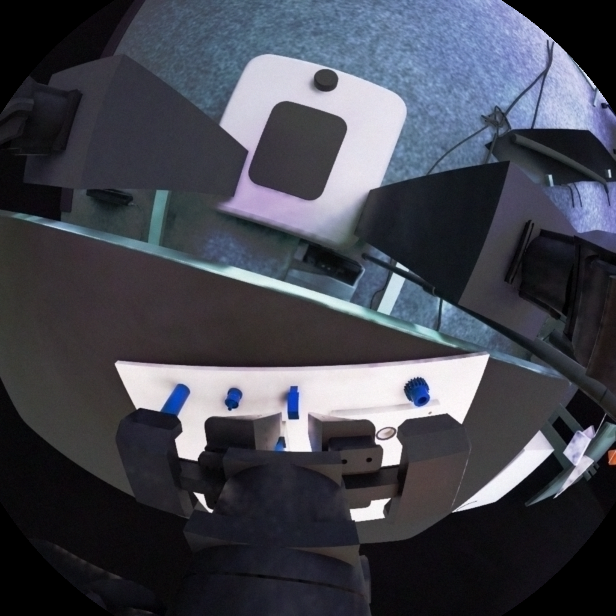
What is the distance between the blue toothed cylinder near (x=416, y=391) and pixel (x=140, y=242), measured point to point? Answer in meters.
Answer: 0.279
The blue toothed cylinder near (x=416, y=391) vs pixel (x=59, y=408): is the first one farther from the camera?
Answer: no
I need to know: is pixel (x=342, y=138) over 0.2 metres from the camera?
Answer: yes
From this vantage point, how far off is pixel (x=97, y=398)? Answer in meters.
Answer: 0.240
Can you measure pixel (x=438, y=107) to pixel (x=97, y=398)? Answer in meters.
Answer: 1.316
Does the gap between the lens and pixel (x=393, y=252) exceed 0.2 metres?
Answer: yes
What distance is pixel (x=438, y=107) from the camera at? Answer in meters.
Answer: 0.686
